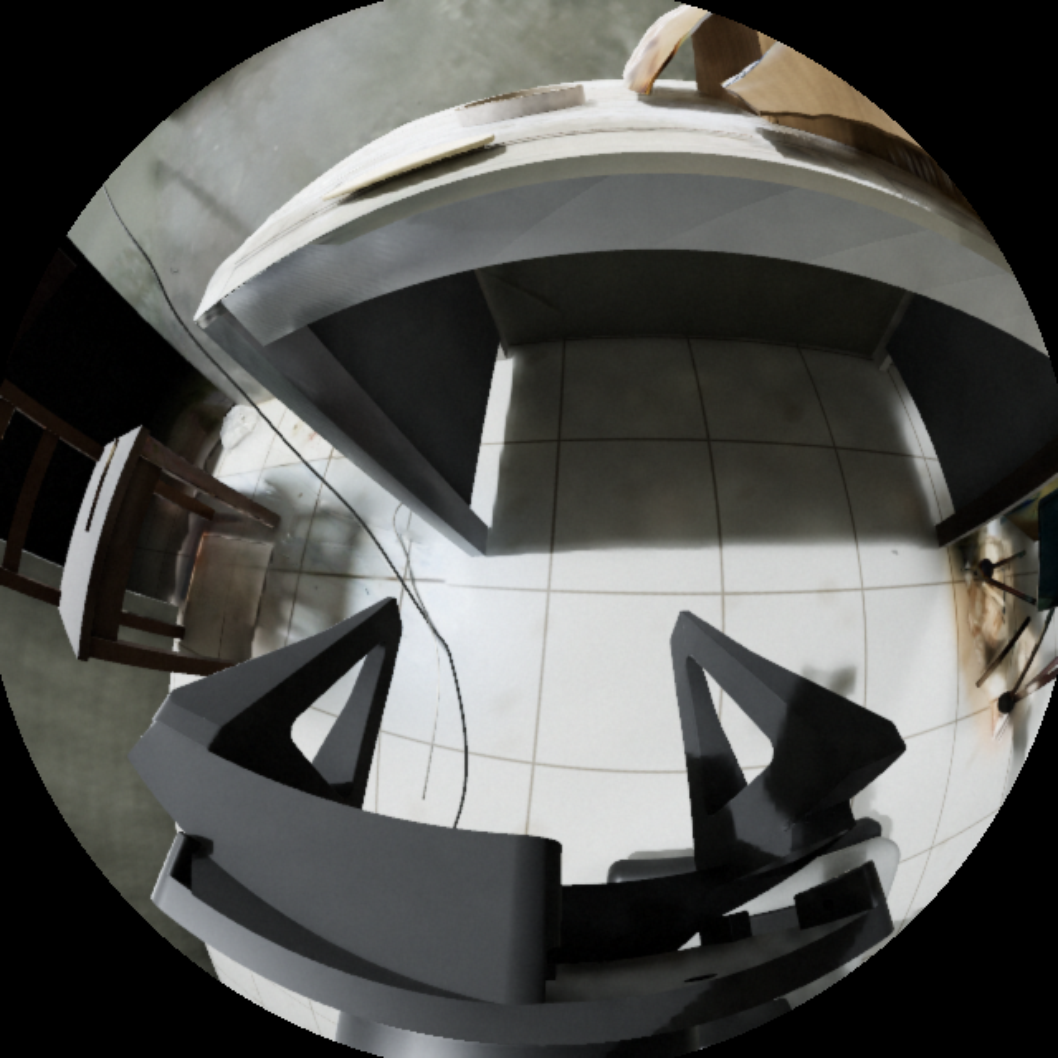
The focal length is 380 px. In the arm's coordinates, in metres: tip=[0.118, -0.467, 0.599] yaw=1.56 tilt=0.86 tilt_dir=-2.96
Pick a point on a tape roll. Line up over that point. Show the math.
Tape roll: pixel (508, 101)
Where the gripper would land: (599, 653)
Error right in the picture: about -0.011 m
Error up in the picture: about 0.285 m
Picture right, in the arm's axes = (cos(yaw), sin(yaw)) = (cos(1.56), sin(1.56)) = (0.011, 1.000)
Picture up, in the arm's axes = (-sin(yaw), cos(yaw)) = (-1.000, 0.011)
Move = error right * picture right + error up * picture up = -0.011 * (0.011, 1.000) + 0.285 * (-1.000, 0.011) = (-0.285, -0.008) m
New position = tip + move = (0.118, -0.467) + (-0.285, -0.008) = (-0.167, -0.475) m
Distance to move = sqrt((-0.285)^2 + (-0.008)^2) = 0.285 m
Already lined up (within 0.02 m)? 0.285 >= 0.02, so no
